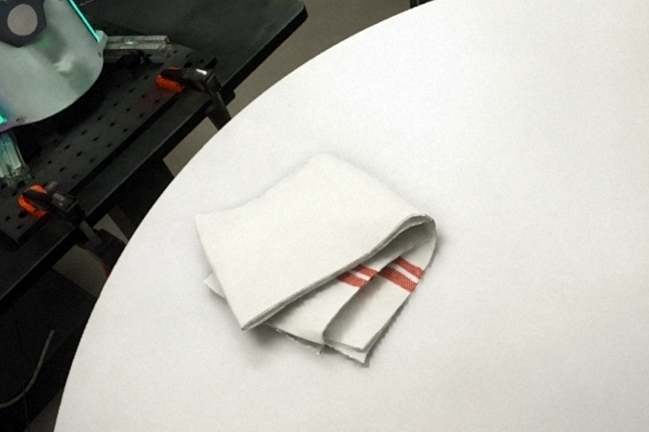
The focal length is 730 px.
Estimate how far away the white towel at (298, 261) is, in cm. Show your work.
Physical size ≈ 17.3 cm
Endpoints: (254, 327), (361, 168)
Size in pixels = √((361 - 254)² + (327 - 168)²) = 192 px
Depth = focal length · physical size / size in pixels = 730 · 17.3 / 192 = 65.8 cm
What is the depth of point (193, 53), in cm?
89.5
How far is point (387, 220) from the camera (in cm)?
60.2
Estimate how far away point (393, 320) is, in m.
0.579
